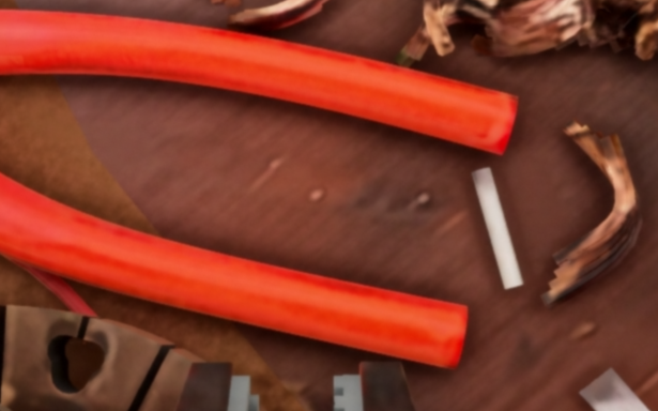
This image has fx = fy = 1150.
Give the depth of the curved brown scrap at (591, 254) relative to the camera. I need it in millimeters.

Around 208 millimeters.

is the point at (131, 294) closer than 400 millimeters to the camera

yes

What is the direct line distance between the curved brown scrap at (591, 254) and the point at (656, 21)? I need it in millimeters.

It's about 44 millimeters.

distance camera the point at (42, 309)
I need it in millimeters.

191 millimeters or so.

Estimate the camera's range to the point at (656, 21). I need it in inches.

About 8.2 inches.

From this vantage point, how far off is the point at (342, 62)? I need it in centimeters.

The depth is 20.8 centimeters.

